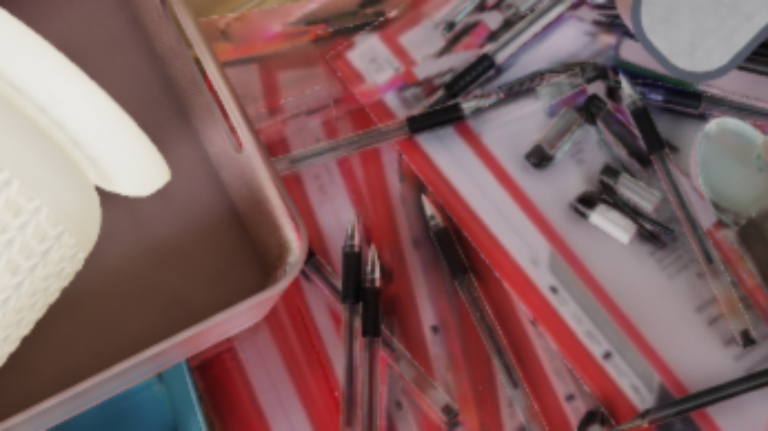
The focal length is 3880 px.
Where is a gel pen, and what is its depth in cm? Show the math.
Location: (425, 383)
Opposite edges: (382, 339), (456, 419)
Apparent size = sqrt((456 - 382)^2 + (419 - 339)^2) = 109 px
True size ≈ 4.7 cm
Depth = focal length * true size / apparent size = 3880 * 4.7 / 109 = 167.3 cm
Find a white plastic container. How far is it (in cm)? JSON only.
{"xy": [1, 169], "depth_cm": 150.6}
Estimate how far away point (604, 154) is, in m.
1.688
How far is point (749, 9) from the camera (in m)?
1.441
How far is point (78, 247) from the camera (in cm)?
153.7
